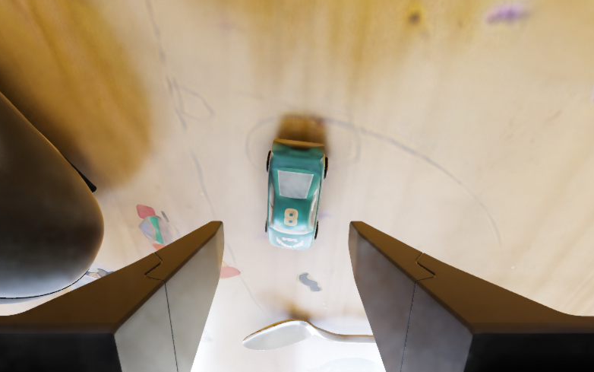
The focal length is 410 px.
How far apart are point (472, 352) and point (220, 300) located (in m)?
0.229

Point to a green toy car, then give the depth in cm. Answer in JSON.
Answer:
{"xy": [294, 186], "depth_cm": 16.4}

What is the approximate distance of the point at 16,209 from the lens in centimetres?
14.1

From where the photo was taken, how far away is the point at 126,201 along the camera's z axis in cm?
21.3

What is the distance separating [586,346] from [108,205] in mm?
209

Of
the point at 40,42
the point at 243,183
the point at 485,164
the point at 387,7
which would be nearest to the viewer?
the point at 387,7

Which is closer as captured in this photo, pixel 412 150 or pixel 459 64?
pixel 459 64

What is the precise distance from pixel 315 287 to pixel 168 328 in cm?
17.0

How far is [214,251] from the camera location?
12.4 centimetres

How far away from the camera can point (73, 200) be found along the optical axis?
0.168m

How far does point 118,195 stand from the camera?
0.210 m

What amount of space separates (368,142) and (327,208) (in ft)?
0.149

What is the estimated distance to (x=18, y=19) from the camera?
140 millimetres

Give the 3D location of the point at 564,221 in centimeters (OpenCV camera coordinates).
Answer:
(11.9, 1.5, 18.9)

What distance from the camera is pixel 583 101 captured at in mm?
143

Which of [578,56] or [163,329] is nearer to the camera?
[163,329]

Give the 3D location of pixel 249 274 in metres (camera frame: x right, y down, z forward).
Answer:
(-0.029, 0.052, 0.252)

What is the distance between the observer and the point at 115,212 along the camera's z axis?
22.1 centimetres

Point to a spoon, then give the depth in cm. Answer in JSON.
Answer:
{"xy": [262, 338], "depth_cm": 29.0}
